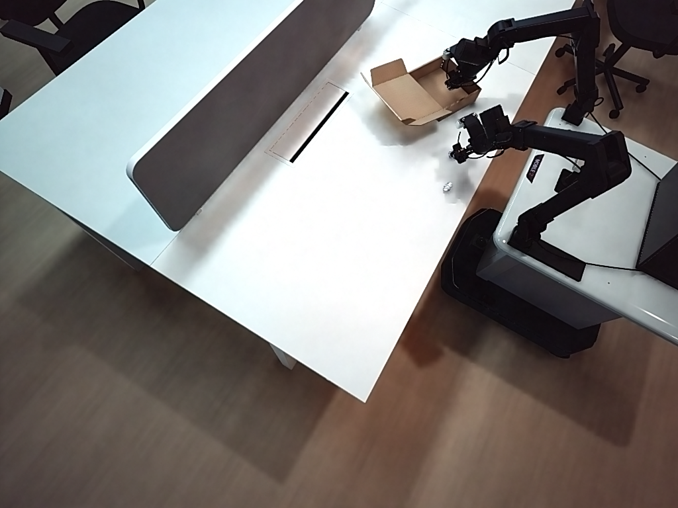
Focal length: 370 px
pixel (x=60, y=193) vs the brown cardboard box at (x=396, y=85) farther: The brown cardboard box at (x=396, y=85).
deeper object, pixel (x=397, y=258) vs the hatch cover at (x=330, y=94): The hatch cover at (x=330, y=94).
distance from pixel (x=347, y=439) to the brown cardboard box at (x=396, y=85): 1.43 m.
